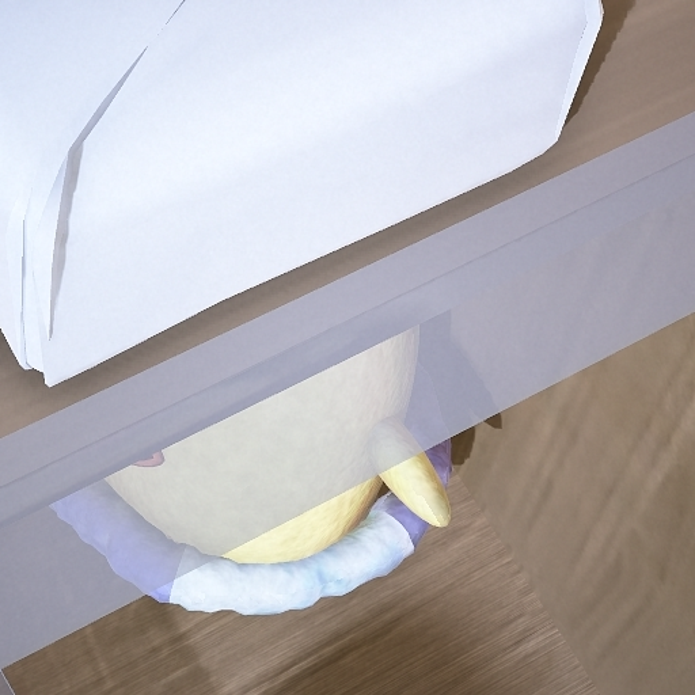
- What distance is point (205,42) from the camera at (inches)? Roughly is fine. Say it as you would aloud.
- Thirteen inches.
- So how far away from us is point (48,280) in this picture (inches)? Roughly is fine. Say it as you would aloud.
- Thirteen inches.
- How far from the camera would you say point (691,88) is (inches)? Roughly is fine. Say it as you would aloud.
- Seventeen inches.
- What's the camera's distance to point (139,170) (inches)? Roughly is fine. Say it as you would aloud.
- Thirteen inches.
